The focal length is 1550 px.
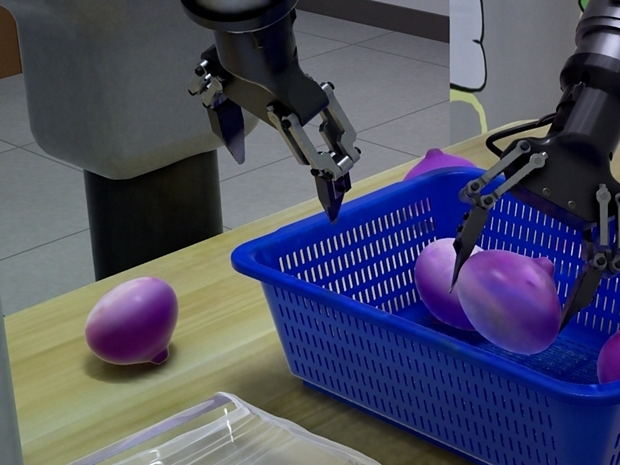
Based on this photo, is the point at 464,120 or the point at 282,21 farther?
the point at 464,120

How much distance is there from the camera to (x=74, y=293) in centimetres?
134.1

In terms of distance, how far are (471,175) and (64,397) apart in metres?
0.37

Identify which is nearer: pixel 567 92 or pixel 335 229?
pixel 567 92

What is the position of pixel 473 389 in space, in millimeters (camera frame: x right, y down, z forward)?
(104, 101, 994)

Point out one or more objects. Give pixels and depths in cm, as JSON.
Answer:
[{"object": "purple onion", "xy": [135, 330], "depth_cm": 117.0}, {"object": "blue plastic basket", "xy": [594, 410], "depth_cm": 93.0}]

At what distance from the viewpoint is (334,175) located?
3.178ft

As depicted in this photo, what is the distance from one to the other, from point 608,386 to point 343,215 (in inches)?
13.22

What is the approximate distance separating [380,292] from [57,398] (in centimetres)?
29.8

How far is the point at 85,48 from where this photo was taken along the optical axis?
4.406ft

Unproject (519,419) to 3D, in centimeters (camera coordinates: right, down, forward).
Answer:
(13.1, 11.7, 97.5)

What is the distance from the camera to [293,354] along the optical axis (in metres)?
1.14

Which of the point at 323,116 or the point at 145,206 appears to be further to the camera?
the point at 145,206

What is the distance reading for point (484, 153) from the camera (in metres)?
1.62

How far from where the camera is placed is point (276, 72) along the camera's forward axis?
94.5 cm

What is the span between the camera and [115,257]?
147.6cm

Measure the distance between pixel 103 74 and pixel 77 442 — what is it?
0.38 meters

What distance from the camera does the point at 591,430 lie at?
94.0 centimetres
